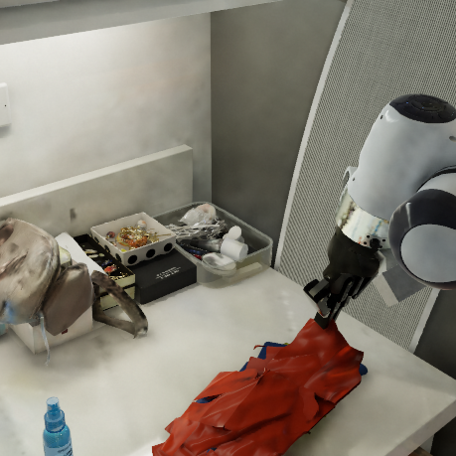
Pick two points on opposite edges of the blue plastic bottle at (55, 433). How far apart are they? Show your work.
True size ≈ 3.1 cm
Endpoints: (41, 435), (70, 432)
Apparent size = sqrt((70 - 41)^2 + (435 - 432)^2) = 29 px
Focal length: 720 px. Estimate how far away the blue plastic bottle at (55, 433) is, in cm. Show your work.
Distance = focal length * true size / apparent size = 720 * 3.1 / 29 = 77.0 cm
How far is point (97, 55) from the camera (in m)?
1.152
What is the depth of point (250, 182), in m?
1.284
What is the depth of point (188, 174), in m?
1.356
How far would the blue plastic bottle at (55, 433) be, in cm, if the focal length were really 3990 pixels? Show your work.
Distance = focal length * true size / apparent size = 3990 * 3.1 / 29 = 426.5 cm
